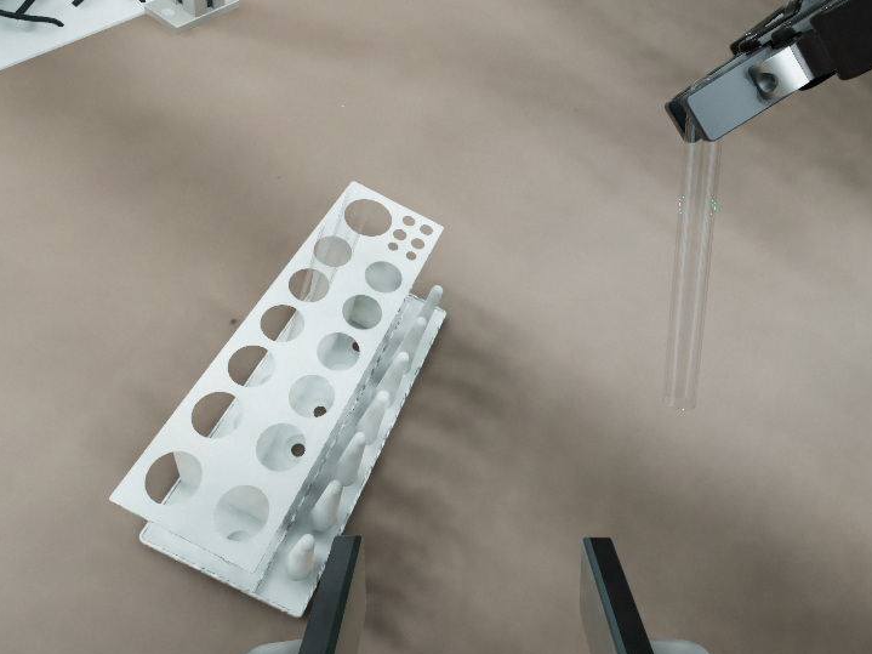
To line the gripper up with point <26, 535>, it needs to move twenty-four centimetres left.
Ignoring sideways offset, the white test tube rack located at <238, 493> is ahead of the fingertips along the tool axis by fifteen centimetres.
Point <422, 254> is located twenty-five centimetres from the end effector's fingertips.
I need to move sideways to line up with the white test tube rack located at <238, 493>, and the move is twelve centimetres left.
